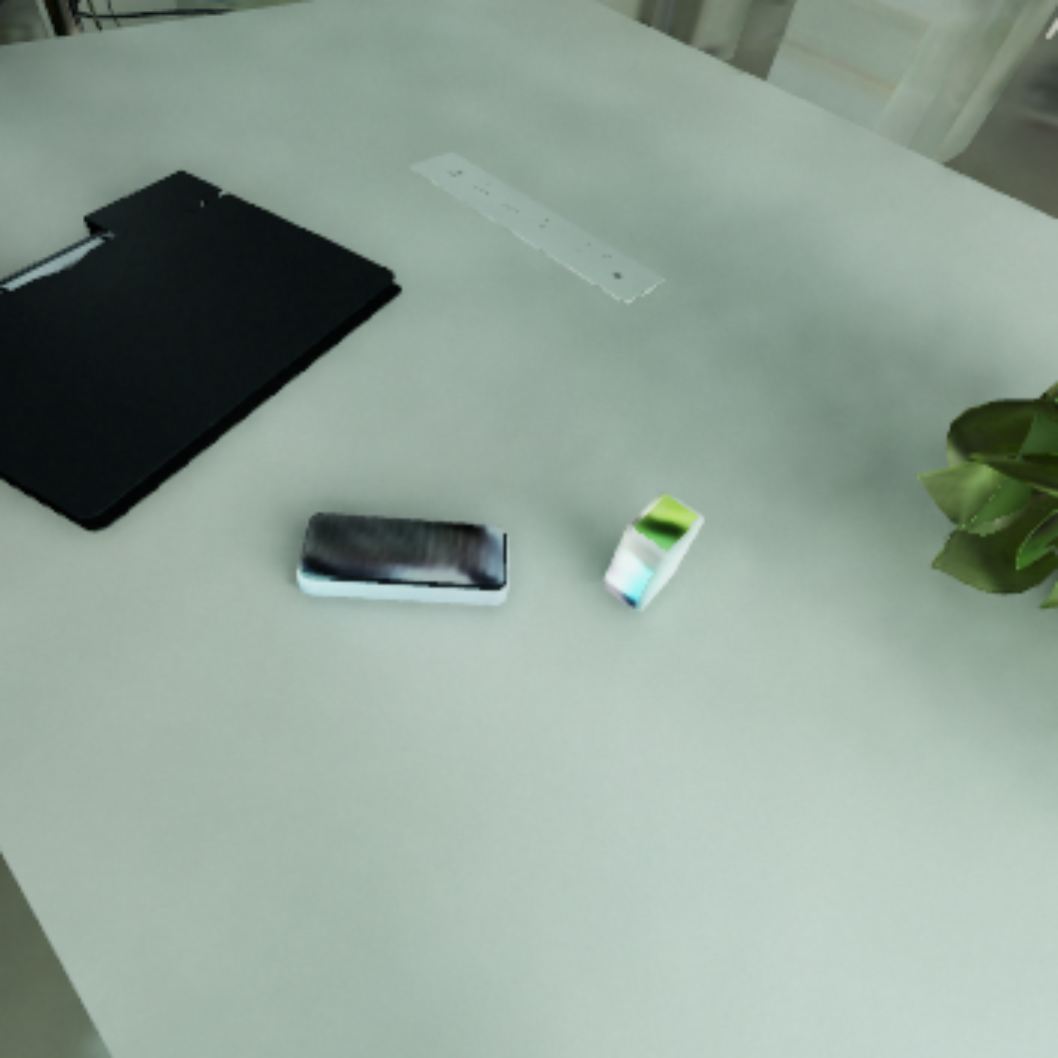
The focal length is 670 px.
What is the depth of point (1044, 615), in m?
0.45
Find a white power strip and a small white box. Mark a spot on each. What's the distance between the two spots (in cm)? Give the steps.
White power strip: at (591, 256), depth: about 64.3 cm
Small white box: at (639, 579), depth: about 39.0 cm
Difference in the image plane: about 30.1 cm
Depth difference = 64.3 - 39.0 = 25.3 cm
Distance = sqrt(difference in the image plane^2 + depth difference^2) = sqrt(30.1^2 + 25.3^2) = 39.3 cm
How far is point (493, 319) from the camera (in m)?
0.57
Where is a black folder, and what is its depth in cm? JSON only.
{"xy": [166, 292], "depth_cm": 51.5}
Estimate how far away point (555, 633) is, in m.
0.40
